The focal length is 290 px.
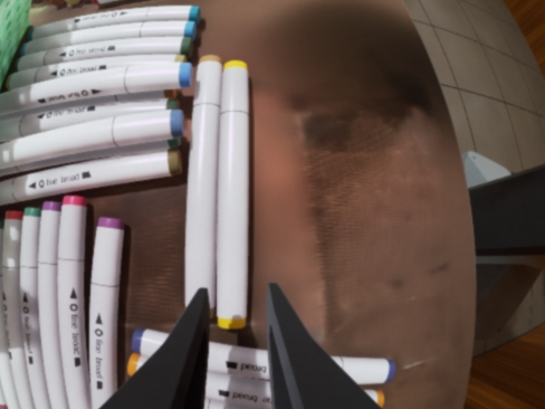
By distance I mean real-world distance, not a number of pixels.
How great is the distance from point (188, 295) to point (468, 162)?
0.750 metres

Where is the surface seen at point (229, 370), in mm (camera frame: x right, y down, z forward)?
(-20, 84, 127)

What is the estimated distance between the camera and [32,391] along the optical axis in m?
0.105

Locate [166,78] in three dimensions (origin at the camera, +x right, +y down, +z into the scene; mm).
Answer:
(-54, -68, 135)

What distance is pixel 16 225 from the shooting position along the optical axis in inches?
4.89

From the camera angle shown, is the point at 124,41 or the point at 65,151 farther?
the point at 124,41

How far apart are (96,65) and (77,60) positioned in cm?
2.1

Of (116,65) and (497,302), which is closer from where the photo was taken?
(116,65)

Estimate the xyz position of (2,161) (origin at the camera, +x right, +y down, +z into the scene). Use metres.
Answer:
(-0.161, -0.030, 0.116)

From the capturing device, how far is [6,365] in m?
0.105

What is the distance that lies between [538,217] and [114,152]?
463mm

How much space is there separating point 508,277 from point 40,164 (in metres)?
0.785

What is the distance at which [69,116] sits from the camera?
13.7cm

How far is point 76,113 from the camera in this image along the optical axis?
0.138m

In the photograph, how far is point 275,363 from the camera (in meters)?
0.084

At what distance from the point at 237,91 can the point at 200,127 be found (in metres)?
0.030

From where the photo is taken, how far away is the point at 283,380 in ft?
0.265

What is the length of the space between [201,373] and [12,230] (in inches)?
5.83

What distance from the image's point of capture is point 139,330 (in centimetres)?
12.8

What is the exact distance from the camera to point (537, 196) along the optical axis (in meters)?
0.271

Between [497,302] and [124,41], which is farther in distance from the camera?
[497,302]
